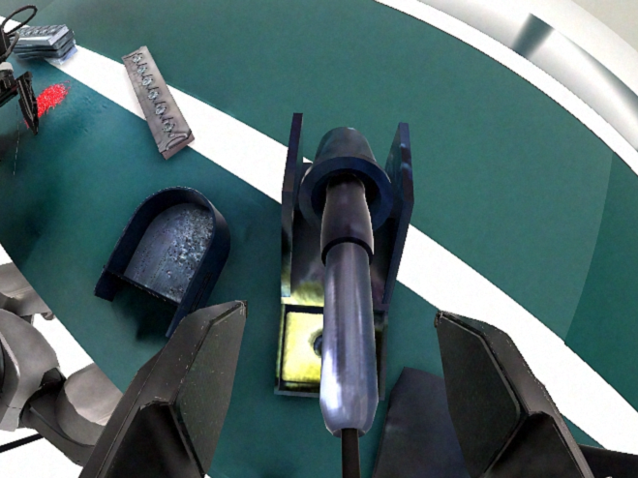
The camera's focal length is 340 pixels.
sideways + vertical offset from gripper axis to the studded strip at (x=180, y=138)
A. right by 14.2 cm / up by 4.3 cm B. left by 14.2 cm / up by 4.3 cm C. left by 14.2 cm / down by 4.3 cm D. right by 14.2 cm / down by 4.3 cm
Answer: B
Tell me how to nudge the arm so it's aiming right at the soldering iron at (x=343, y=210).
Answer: Right by 0.1 cm / up by 1.9 cm
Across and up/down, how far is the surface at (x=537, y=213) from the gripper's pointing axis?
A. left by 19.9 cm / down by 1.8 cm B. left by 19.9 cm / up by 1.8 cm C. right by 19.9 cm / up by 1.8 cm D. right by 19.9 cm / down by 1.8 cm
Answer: D
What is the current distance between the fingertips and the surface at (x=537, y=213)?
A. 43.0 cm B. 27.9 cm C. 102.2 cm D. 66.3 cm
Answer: B
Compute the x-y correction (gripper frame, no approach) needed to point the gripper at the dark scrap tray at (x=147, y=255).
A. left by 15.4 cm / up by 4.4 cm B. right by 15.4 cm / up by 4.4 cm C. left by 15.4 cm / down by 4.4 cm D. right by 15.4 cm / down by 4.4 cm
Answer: C
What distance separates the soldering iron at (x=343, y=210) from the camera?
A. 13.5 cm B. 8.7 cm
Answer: A
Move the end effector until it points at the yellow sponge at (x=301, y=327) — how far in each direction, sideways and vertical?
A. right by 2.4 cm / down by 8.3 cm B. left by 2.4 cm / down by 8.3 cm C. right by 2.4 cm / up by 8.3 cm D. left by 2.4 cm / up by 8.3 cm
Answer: B
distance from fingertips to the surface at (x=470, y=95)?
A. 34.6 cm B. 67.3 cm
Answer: A
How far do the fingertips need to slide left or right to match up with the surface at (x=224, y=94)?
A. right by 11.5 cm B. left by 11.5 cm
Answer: B
